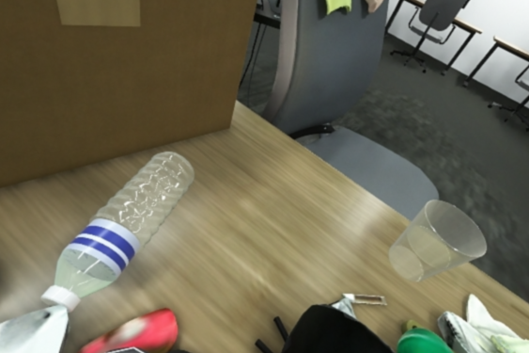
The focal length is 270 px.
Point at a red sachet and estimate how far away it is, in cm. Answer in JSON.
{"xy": [140, 330], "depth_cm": 24.8}
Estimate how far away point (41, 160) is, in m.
0.31
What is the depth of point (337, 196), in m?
0.48
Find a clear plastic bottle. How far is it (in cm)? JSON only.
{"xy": [129, 225], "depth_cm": 26.2}
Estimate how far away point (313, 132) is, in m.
1.00
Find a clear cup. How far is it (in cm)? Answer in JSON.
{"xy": [443, 228], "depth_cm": 40.1}
